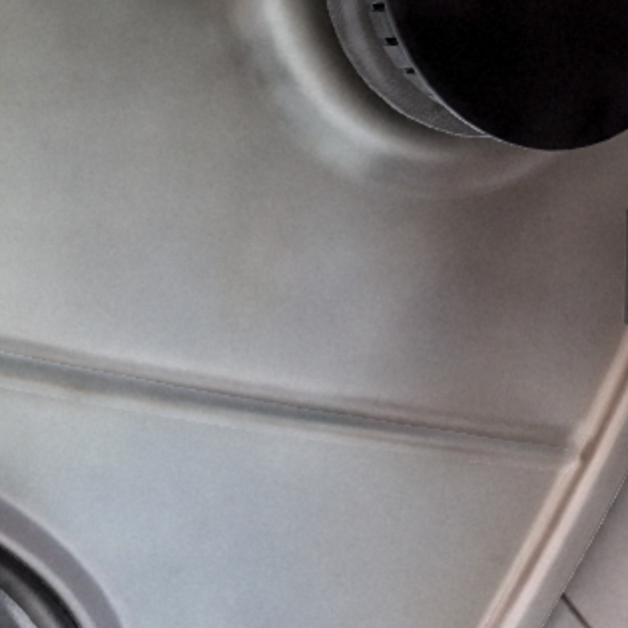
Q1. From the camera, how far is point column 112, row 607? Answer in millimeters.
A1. Around 200 millimeters.

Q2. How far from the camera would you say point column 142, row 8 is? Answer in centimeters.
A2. Around 14.5 centimeters.

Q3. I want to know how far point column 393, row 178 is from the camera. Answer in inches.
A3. Around 6.9 inches.

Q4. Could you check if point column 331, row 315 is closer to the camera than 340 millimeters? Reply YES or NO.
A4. YES.

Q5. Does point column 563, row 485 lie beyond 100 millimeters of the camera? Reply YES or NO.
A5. YES.

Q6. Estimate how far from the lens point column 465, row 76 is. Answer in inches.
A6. Around 4.9 inches.

